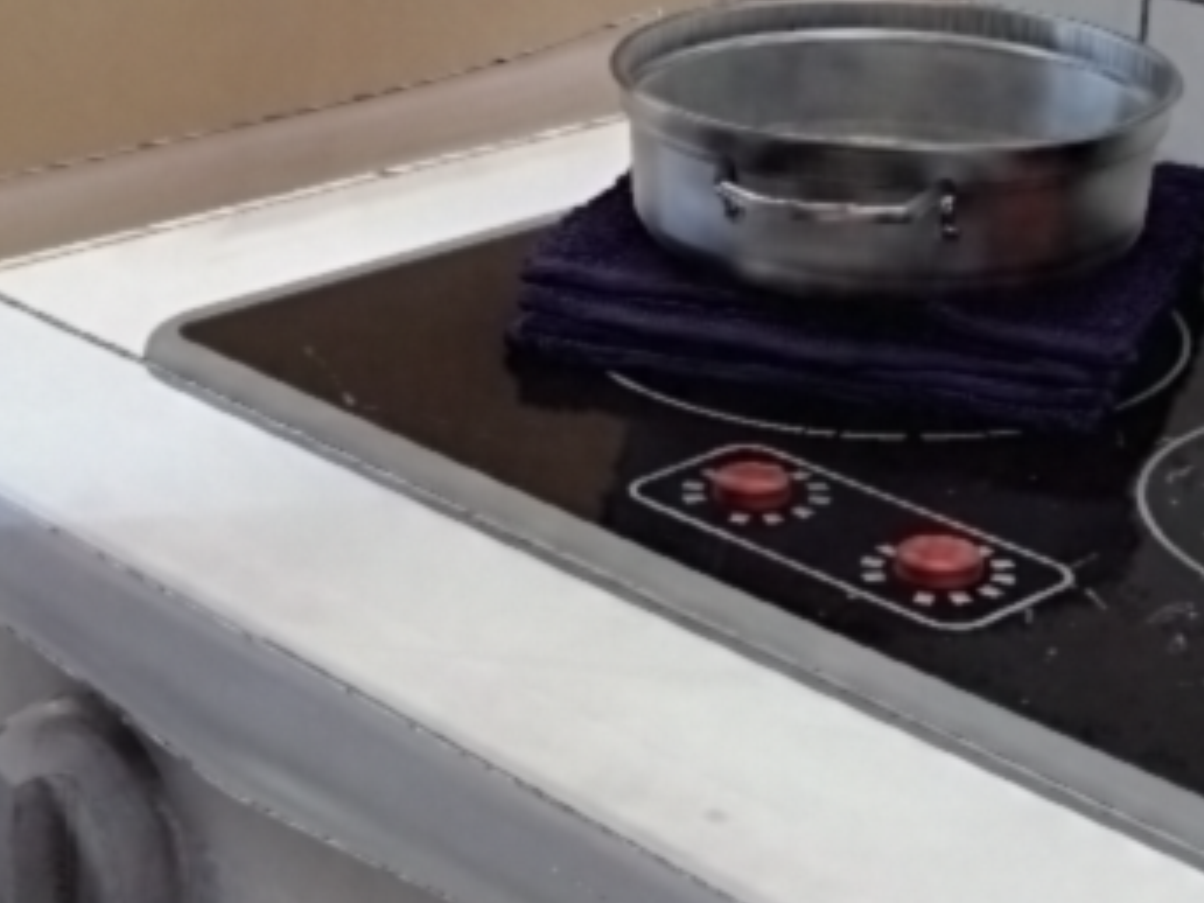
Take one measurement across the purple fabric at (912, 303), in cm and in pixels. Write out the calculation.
True span ≈ 10.9 cm
Edge pixels: (521, 308), (1175, 300)
Apparent span = √((1175 − 521)² + (308 − 300)²) = 654 px
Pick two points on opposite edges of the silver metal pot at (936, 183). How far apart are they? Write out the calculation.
True span ≈ 8.7 cm
Edge pixels: (630, 148), (1154, 148)
Apparent span = 1154 − 630 = 524 px
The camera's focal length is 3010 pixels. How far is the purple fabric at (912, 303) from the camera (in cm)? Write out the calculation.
Distance from the camera = focal length × true span / apparent span = 3010 × 10.9 / 654 = 50.2 cm
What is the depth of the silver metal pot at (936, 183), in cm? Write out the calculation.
Distance from the camera = focal length × true span / apparent span = 3010 × 8.7 / 524 = 50.0 cm
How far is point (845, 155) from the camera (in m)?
0.477
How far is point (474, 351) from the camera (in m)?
0.508
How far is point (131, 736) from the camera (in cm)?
46.7
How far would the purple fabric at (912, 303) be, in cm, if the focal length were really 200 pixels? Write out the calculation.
Distance from the camera = focal length × true span / apparent span = 200 × 10.9 / 654 = 3.3 cm
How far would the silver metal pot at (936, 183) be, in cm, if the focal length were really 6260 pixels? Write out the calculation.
Distance from the camera = focal length × true span / apparent span = 6260 × 8.7 / 524 = 103.9 cm
